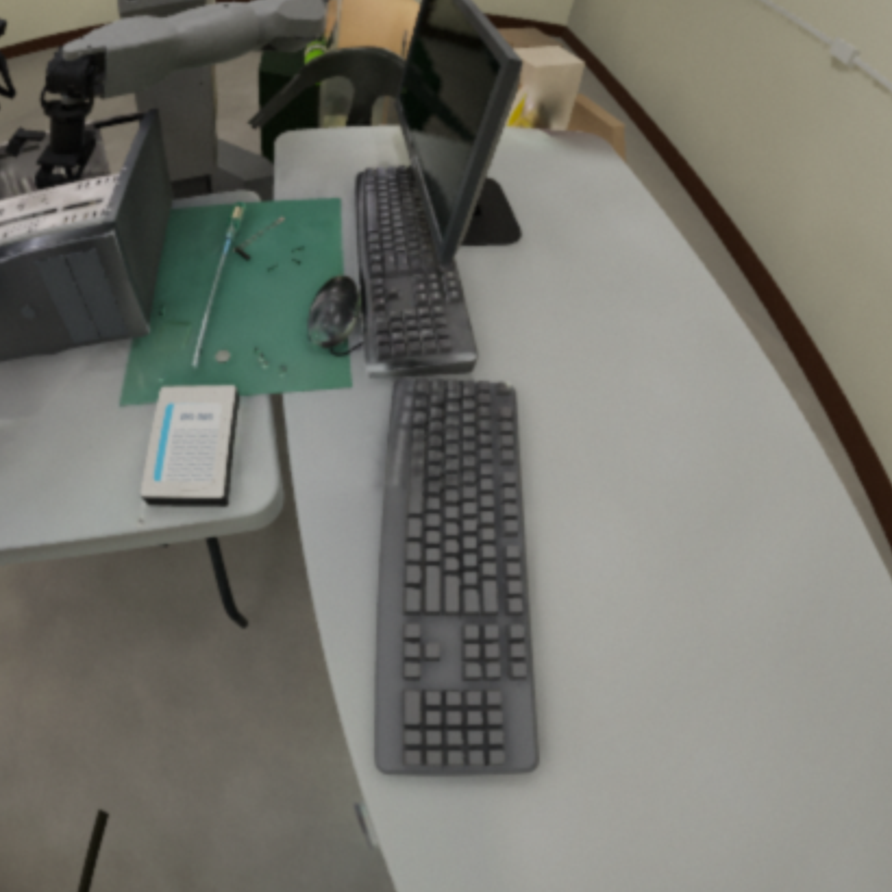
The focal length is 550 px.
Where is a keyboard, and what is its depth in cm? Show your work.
Location: (449, 523)
Opposite edges: (378, 577), (528, 577)
Size in pixels = 528 − 378 = 150 px
Real size ≈ 15.3 cm
Depth = focal length × real size / size in pixels = 550 × 15.3 / 150 = 56.1 cm
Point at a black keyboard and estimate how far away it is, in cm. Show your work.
Location: (397, 270)
Opposite edges: (359, 274), (456, 268)
Size in pixels = √((456 − 359)² + (274 − 268)²) = 97 px
Real size ≈ 14.0 cm
Depth = focal length × real size / size in pixels = 550 × 14.0 / 97 = 79.4 cm
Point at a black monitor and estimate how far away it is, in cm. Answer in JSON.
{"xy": [455, 42], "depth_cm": 63.8}
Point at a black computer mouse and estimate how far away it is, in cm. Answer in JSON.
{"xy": [327, 314], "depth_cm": 67.9}
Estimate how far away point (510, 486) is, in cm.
60.4
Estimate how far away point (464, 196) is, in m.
0.623
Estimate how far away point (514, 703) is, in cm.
46.9
